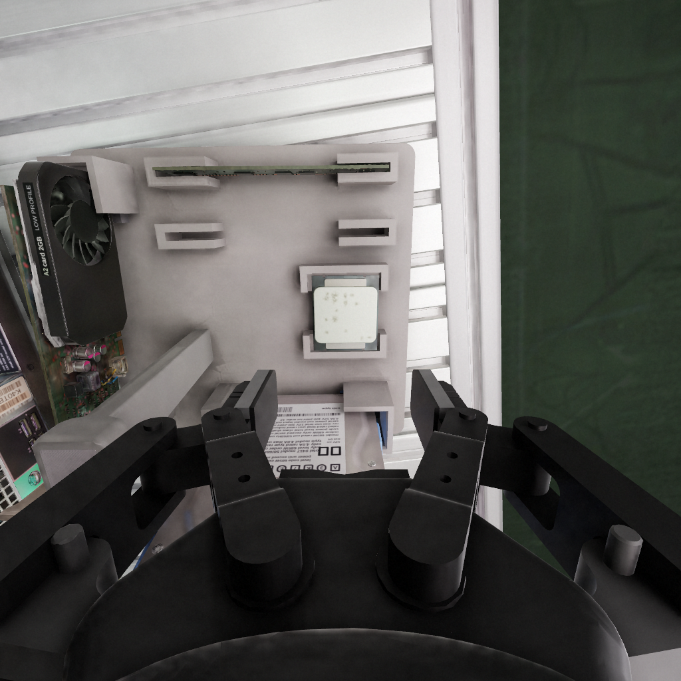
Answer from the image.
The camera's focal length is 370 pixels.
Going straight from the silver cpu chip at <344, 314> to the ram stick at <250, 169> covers 10cm.
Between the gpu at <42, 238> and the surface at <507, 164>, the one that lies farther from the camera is the surface at <507, 164>.
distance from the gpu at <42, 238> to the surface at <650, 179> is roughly 135cm
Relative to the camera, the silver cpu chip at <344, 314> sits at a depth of 25cm.
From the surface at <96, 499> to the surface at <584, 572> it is 10cm.
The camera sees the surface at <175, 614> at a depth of 6cm.
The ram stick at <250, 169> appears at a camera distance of 21cm.
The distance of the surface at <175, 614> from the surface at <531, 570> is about 6cm.
